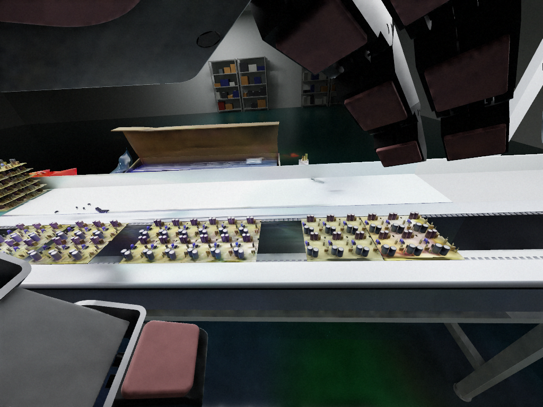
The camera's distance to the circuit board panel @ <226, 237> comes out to 0.457 meters.
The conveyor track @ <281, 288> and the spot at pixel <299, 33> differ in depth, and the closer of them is the spot at pixel <299, 33>.
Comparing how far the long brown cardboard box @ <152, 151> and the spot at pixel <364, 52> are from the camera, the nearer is the spot at pixel <364, 52>.
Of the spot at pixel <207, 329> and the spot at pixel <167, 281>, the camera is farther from the spot at pixel <207, 329>.
